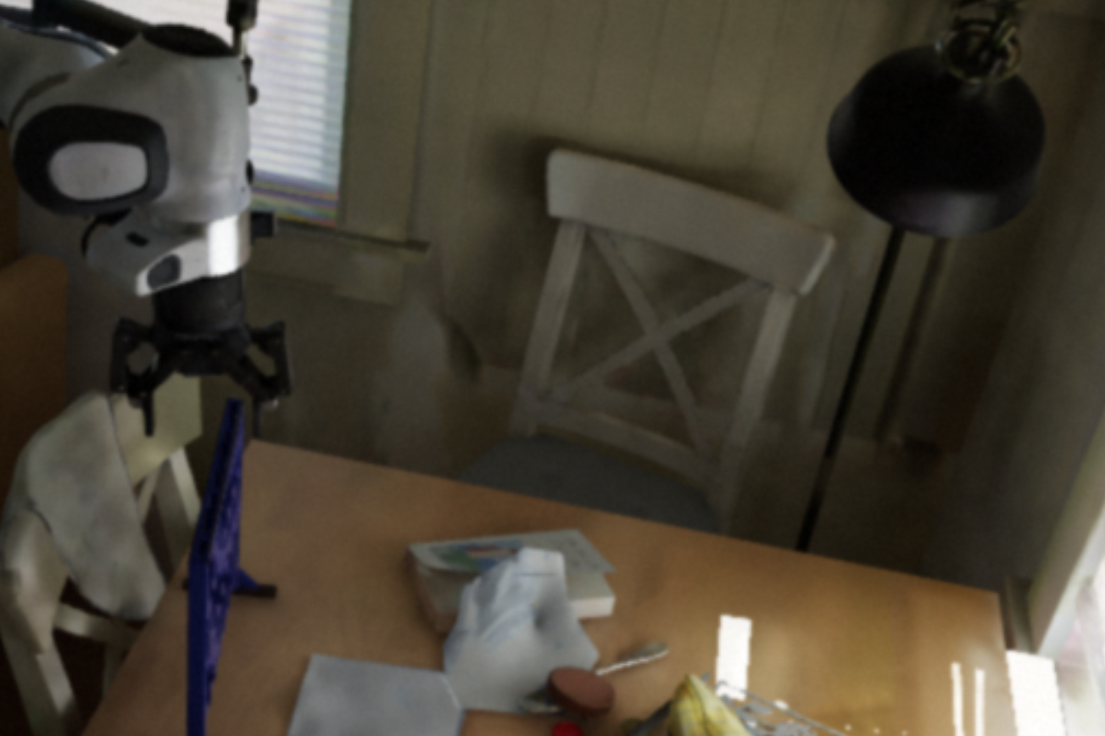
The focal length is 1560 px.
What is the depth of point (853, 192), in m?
1.478
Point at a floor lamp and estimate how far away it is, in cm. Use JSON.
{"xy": [978, 137], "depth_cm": 141.1}
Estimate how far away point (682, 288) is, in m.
2.372
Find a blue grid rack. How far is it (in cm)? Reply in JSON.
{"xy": [207, 572], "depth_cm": 130.1}
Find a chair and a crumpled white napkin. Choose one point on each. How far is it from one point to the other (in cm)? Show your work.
Chair: pixel (631, 198), depth ~ 224.7 cm
Crumpled white napkin: pixel (488, 633), depth ~ 159.9 cm
Difference in the image plane ~ 62.7 cm
Depth difference = 224.7 - 159.9 = 64.8 cm
Distance = sqrt(difference in the image plane**2 + depth difference**2) = sqrt(62.7**2 + 64.8**2) = 90.2 cm
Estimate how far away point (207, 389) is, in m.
2.683
